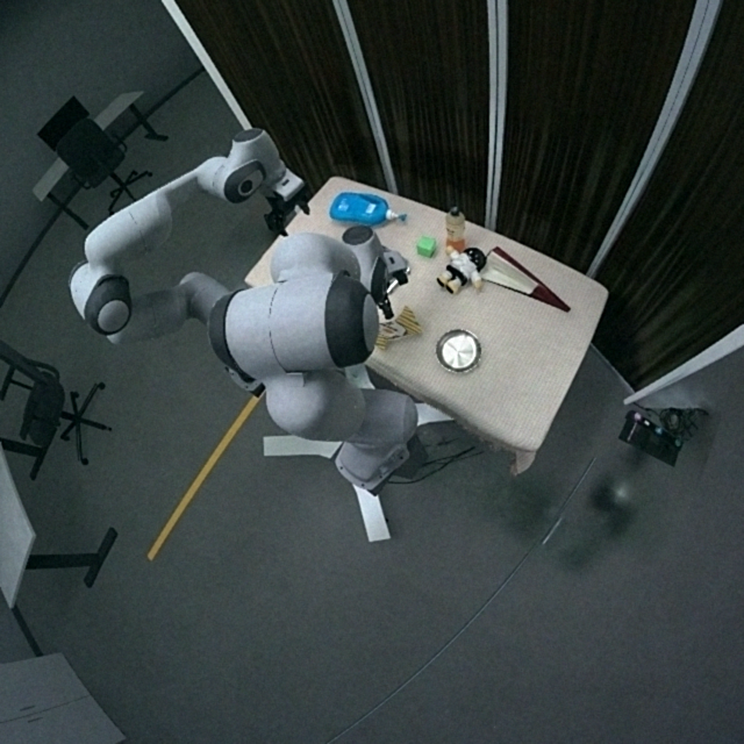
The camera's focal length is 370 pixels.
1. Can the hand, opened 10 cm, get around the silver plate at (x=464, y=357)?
no
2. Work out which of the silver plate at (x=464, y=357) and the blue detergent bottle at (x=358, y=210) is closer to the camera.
the silver plate
